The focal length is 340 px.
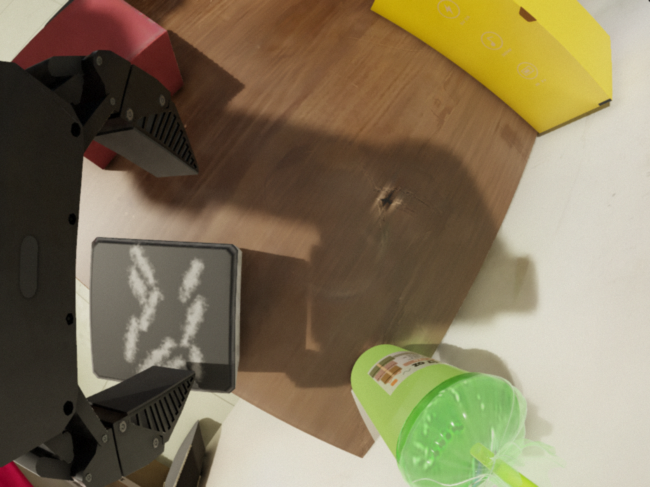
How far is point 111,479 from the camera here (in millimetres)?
82

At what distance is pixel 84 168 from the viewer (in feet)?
0.83

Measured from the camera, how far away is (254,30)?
0.970 feet

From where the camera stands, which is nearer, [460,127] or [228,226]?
[228,226]

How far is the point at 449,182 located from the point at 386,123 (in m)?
0.09

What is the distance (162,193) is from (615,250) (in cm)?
37.0

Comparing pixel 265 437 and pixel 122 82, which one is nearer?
pixel 122 82

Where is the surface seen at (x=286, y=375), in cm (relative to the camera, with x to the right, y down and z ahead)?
(-3.4, 11.7, 28.2)

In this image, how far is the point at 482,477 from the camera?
0.421 ft

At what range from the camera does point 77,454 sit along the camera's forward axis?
0.247 feet

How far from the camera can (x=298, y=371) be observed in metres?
0.28

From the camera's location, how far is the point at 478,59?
317 millimetres

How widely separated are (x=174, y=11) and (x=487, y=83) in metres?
0.37

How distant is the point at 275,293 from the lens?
0.28 meters

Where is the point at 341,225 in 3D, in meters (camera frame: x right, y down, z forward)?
(0.014, -0.016, 0.301)

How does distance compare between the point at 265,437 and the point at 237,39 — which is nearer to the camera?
the point at 237,39

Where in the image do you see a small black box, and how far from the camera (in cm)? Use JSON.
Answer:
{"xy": [194, 327], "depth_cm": 19.3}

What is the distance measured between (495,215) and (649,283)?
0.671 ft

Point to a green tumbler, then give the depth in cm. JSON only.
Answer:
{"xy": [434, 435], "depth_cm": 14.2}
